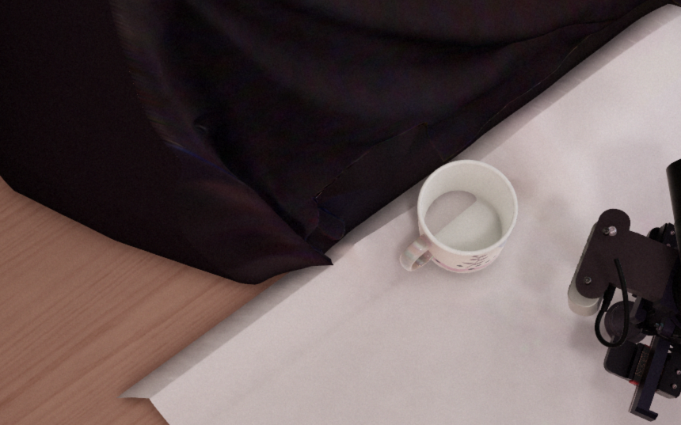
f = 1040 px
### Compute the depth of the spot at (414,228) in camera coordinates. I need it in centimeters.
about 93.3 centimetres

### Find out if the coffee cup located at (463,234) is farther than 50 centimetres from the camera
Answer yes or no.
yes

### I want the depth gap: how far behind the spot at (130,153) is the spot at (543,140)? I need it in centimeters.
about 14.0 centimetres

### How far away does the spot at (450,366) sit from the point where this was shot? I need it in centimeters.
about 91.0 centimetres

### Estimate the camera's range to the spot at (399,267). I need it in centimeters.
about 93.7 centimetres

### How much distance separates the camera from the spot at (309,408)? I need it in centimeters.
about 90.5 centimetres

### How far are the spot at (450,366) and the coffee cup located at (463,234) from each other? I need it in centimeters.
about 11.9 centimetres

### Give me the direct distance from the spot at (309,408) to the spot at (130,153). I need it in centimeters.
about 27.5 centimetres

